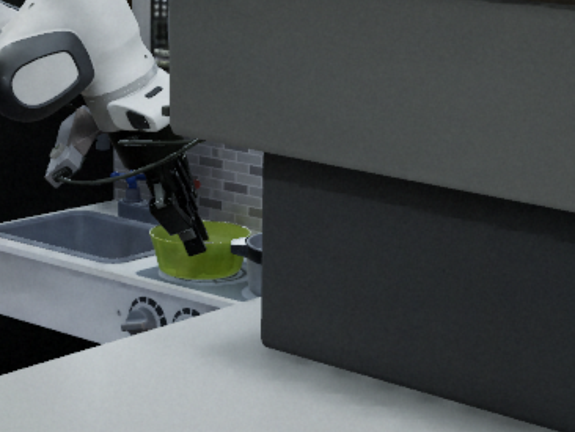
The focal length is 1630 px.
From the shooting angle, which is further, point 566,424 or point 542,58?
point 566,424

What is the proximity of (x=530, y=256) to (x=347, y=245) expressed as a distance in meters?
0.121

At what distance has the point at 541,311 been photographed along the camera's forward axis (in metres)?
0.842

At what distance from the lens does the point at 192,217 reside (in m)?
1.839

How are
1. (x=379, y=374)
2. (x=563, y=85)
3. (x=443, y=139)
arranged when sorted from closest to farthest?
1. (x=563, y=85)
2. (x=443, y=139)
3. (x=379, y=374)

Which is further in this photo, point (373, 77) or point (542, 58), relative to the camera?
point (373, 77)

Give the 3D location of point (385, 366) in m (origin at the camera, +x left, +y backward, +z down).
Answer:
(-0.055, -0.918, 0.085)

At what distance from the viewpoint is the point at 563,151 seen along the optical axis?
2.576ft

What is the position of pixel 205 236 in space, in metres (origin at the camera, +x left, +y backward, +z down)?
(0.095, -1.884, 0.024)

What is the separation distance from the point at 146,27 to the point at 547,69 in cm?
131.9

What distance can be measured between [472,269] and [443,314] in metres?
0.034

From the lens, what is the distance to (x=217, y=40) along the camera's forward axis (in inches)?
36.38

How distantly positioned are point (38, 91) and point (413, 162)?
91.8 centimetres

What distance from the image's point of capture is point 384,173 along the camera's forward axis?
33.98 inches

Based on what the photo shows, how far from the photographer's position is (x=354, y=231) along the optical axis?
0.916 metres

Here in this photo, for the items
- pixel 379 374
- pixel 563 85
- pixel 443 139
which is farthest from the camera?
pixel 379 374

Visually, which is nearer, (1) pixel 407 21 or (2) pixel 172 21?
(1) pixel 407 21

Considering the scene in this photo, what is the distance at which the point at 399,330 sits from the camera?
907 millimetres

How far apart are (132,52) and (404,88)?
932 mm

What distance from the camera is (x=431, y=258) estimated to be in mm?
884

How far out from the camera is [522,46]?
790mm

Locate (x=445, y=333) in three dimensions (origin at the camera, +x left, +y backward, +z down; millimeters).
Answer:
(-86, -886, 64)

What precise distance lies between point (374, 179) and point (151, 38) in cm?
119.1
